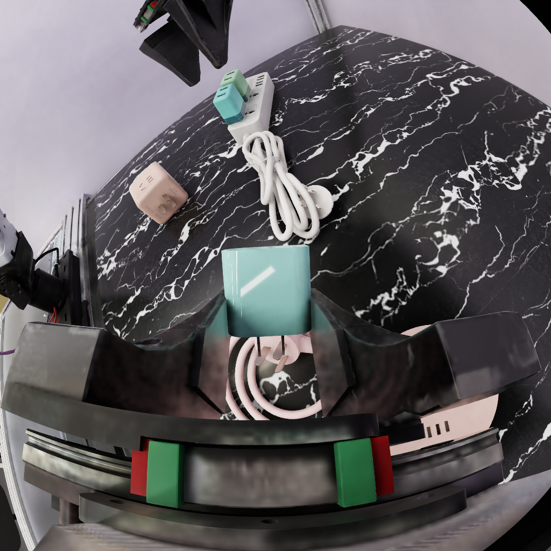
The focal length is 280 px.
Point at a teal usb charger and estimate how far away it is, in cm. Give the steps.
Location: (283, 282)
Endpoints: (265, 246), (269, 336)
Size in pixels = √((269 − 265)² + (336 − 246)²) = 90 px
Physical size ≈ 4.2 cm
Distance = focal length × physical size / size in pixels = 280 × 4.2 / 90 = 13.1 cm
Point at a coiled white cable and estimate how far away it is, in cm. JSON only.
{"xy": [313, 204], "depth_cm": 23.7}
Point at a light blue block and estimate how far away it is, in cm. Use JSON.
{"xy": [229, 108], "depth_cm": 31.4}
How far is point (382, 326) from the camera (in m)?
0.209
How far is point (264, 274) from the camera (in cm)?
12.6
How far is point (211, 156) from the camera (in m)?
0.381
